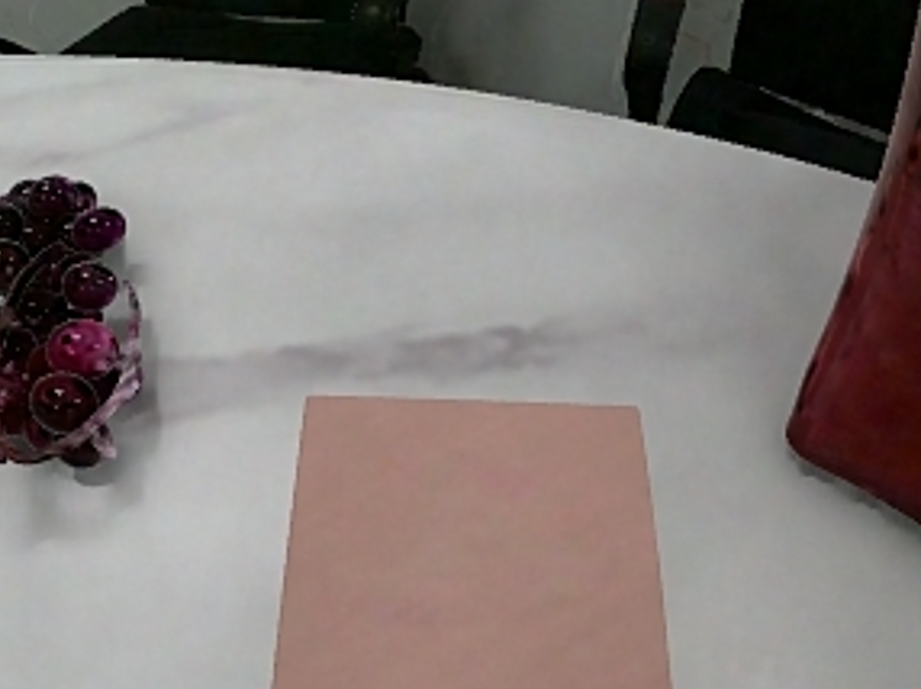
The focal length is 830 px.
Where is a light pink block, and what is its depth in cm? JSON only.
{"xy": [423, 568], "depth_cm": 12.6}
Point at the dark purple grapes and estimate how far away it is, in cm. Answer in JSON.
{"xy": [56, 294], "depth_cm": 28.5}
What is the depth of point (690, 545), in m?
0.241
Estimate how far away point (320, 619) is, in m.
0.122
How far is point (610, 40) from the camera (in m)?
1.012
